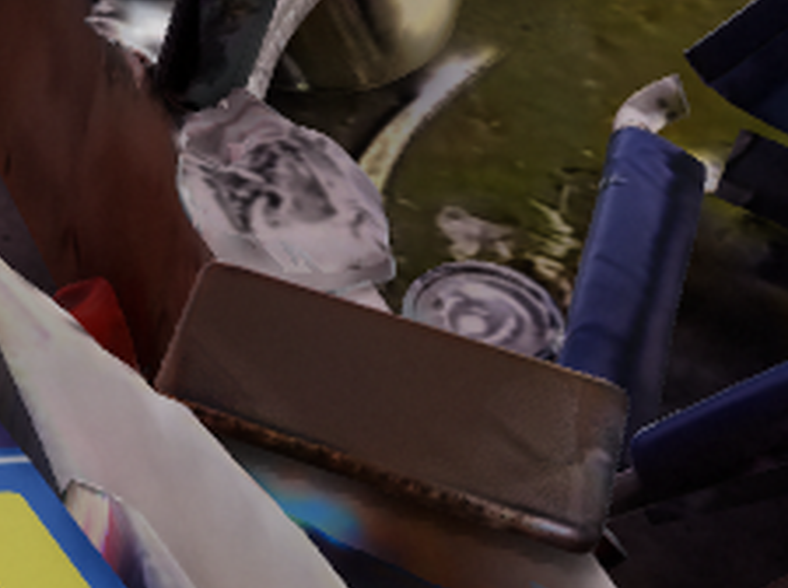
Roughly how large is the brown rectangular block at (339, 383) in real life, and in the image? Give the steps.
Real size: about 16.5 cm
Endpoints: (175, 329), (615, 475)
Apparent size = sqrt((615 - 175)^2 + (475 - 329)^2) = 464 px
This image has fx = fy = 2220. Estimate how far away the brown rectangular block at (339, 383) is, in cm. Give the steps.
Distance = focal length * real size / apparent size = 2220 * 16.5 / 464 = 78.9 cm
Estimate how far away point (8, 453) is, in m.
0.647
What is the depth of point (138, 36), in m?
1.371
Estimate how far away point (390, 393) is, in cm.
79.2
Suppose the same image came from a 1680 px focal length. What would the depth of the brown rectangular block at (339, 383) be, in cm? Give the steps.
Distance = focal length * real size / apparent size = 1680 * 16.5 / 464 = 59.7 cm
